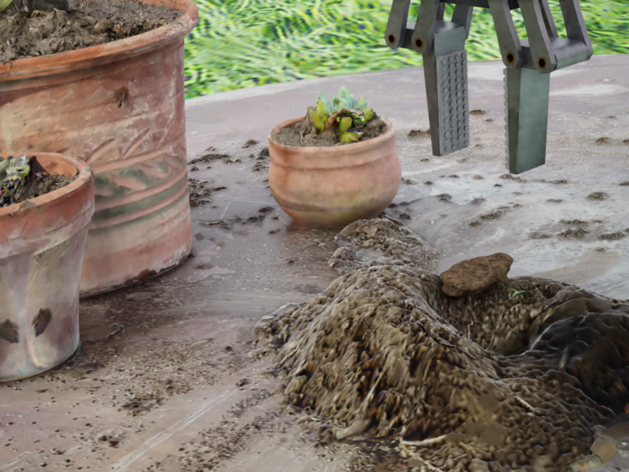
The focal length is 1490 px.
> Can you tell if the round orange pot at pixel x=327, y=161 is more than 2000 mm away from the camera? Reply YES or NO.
NO.
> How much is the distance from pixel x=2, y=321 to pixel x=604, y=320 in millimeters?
Straight-line distance, pixel x=2, y=321 to pixel x=604, y=320: 318 mm.
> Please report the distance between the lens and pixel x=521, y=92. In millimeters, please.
The depth of pixel x=521, y=92 is 742 mm.
